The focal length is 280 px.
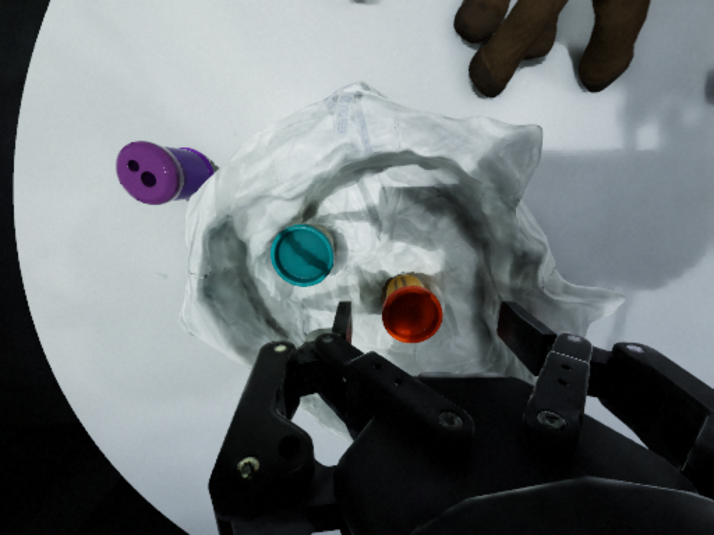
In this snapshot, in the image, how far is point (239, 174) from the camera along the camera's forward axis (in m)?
0.19

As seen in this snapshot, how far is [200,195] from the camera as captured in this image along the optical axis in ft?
0.64

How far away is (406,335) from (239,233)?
16.4 cm

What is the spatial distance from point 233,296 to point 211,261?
1.49 inches

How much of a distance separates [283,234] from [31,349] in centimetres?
174.3

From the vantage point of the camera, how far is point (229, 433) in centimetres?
7.2

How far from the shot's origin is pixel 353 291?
28.1 cm

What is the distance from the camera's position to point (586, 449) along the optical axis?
0.227 feet

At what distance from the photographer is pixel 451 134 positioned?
15.3 cm

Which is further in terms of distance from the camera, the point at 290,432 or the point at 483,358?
the point at 483,358

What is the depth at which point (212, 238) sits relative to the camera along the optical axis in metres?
0.19

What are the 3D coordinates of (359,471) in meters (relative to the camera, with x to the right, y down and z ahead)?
(0.000, 0.048, 0.065)

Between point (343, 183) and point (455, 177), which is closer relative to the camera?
point (455, 177)

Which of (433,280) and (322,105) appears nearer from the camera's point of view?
(322,105)

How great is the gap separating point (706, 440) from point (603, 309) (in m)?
0.17

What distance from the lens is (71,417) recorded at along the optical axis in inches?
51.85

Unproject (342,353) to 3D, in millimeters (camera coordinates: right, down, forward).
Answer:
(-6, 32, 104)

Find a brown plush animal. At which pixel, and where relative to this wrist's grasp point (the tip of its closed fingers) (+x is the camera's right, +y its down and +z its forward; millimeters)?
(480, 17), offset (48, -202, 24)
